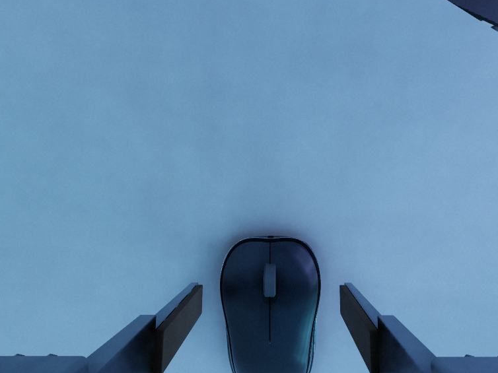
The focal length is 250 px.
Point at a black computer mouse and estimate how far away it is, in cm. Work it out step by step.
Location: (286, 294)
Endpoints: (223, 312), (317, 312)
Apparent span = 317 − 223 = 94 px
Real span ≈ 5.2 cm
Depth = focal length × real span ÷ apparent span = 250 × 5.2 ÷ 94 = 13.8 cm
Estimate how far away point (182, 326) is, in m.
0.107
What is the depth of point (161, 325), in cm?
9.3
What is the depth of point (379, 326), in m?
0.088
